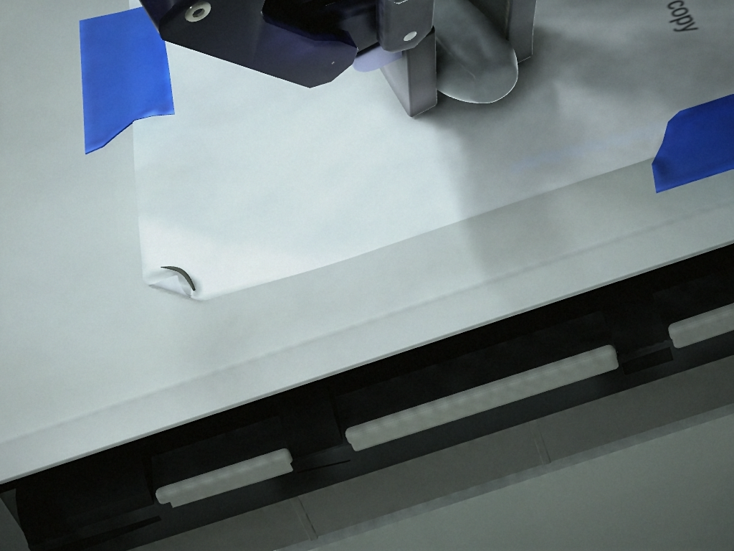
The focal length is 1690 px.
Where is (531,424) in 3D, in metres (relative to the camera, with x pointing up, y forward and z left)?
(-0.033, 0.377, -0.037)

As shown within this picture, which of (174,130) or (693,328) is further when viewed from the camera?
(174,130)

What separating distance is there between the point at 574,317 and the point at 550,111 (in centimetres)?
4.7

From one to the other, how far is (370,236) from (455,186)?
22 mm

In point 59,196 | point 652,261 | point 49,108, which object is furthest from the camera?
point 49,108

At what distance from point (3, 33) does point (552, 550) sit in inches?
8.51

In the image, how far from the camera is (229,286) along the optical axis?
0.365 meters

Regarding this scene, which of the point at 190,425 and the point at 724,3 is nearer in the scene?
the point at 190,425

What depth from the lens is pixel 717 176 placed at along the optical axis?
1.132 ft

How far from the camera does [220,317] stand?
14.12 inches

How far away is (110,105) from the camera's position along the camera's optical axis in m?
0.435

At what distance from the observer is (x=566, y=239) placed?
1.130 feet

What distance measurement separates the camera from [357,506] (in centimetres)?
38.5

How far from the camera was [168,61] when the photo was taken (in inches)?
17.46

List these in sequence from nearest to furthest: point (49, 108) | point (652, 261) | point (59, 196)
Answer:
point (652, 261) < point (59, 196) < point (49, 108)

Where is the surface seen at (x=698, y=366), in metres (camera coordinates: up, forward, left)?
(-0.020, 0.374, -0.073)

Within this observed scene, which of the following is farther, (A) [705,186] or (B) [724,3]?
(B) [724,3]

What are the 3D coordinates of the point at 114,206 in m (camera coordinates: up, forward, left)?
(0.016, 0.401, 0.060)

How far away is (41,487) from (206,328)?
53 mm

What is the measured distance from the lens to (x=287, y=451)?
361mm

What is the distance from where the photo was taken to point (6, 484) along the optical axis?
353 mm

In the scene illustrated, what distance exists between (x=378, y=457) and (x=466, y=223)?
0.177 ft

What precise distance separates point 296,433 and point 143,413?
0.035m
